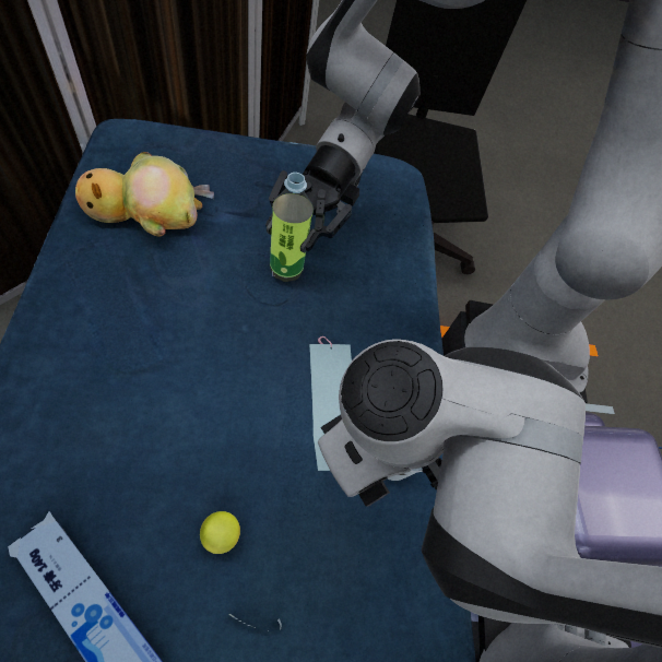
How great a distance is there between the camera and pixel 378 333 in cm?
84.2

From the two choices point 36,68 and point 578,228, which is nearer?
point 578,228

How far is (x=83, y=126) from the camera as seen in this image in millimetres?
1300

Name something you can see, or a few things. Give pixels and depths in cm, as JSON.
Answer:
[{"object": "yellow ball", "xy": [225, 531], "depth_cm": 60.0}, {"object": "clear bottle", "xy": [285, 213], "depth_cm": 71.7}, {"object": "yellow plush toy", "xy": [160, 189], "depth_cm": 80.5}]

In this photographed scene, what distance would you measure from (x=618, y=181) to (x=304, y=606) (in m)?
0.615

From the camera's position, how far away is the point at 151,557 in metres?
0.617

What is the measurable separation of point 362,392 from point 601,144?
1.284 feet

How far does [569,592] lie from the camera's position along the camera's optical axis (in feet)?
0.858

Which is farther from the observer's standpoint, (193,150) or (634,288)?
(193,150)

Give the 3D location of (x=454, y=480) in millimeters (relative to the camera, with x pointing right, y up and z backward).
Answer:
(87, -104, -335)

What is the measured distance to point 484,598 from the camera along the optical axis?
0.298m

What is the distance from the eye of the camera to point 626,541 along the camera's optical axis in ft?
2.264

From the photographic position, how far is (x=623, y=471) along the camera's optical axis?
2.444 ft

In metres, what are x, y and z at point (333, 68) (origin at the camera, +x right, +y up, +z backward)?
(0.004, 0.387, -0.706)

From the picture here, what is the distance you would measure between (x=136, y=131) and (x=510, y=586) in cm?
105.5

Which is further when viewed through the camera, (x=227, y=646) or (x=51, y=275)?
(x=51, y=275)

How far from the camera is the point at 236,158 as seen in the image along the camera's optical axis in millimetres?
1011

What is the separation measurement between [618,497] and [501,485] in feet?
1.778
